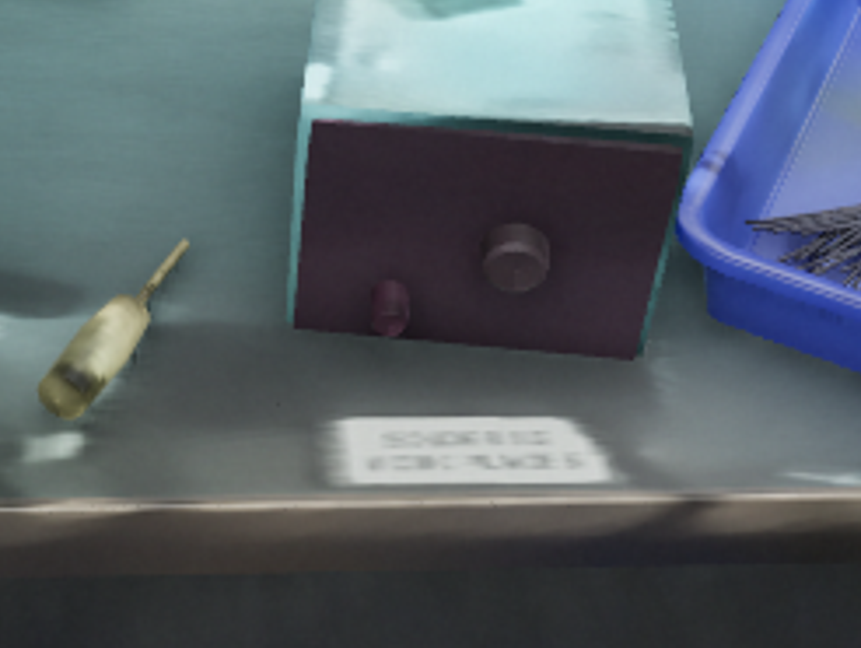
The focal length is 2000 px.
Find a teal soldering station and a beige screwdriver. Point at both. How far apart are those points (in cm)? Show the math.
Teal soldering station: pixel (463, 134), depth ≈ 65.0 cm
Beige screwdriver: pixel (89, 373), depth ≈ 66.6 cm
Offset across the image ≈ 14.6 cm
Depth offset = 66.6 - 65.0 = 1.6 cm
Distance = sqrt(offset across the image^2 + depth offset^2) = sqrt(14.6^2 + 1.6^2) = 14.7 cm
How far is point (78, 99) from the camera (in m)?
0.82
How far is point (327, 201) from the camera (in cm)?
67.4
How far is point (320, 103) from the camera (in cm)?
65.0
